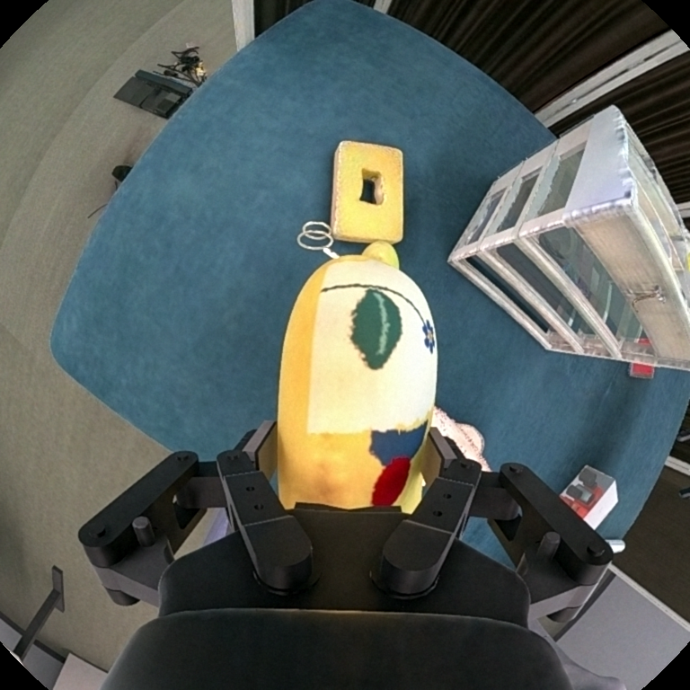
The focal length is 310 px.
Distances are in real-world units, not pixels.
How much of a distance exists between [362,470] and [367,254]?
0.12 m

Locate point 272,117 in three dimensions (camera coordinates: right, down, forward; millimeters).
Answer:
(-85, -268, 294)

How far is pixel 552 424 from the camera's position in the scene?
1.343 ft

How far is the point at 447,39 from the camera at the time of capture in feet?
1.56

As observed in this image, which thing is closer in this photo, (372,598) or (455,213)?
(372,598)

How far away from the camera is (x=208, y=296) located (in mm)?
308

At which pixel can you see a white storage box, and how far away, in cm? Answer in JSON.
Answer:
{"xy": [571, 175], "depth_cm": 19.4}

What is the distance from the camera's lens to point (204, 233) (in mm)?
299

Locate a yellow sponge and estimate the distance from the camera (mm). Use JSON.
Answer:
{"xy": [350, 158], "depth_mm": 285}

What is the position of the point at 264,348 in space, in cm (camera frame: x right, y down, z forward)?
(-8.5, 0.3, 32.4)

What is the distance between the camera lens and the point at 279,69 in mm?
285

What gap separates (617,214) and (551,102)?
681 millimetres

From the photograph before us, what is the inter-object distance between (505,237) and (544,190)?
0.06 meters

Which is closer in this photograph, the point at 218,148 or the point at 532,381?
the point at 218,148

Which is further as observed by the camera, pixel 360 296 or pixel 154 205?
pixel 154 205

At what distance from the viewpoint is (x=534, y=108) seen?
51.7 cm

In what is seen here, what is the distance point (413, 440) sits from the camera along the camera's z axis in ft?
0.40

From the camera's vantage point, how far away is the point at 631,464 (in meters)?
0.49

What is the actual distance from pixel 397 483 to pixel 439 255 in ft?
0.96
